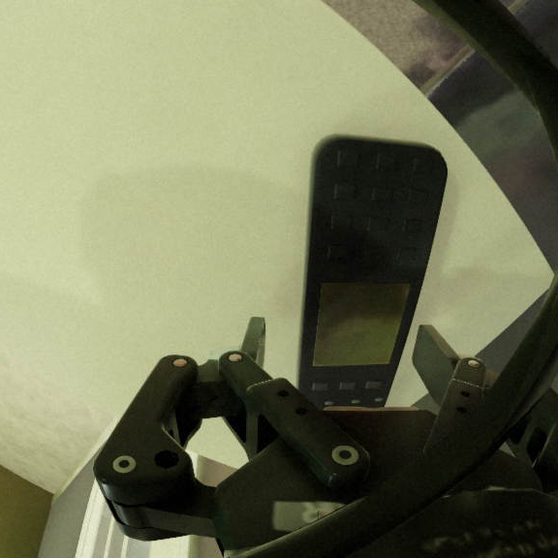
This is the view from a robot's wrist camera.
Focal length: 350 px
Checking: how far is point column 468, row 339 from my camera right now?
Around 19.2 centimeters
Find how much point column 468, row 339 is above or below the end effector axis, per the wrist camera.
Down: 1.6 centimeters
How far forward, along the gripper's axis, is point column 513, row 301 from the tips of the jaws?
Around 0.8 centimeters
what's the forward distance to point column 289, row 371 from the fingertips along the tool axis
Around 1.0 centimeters
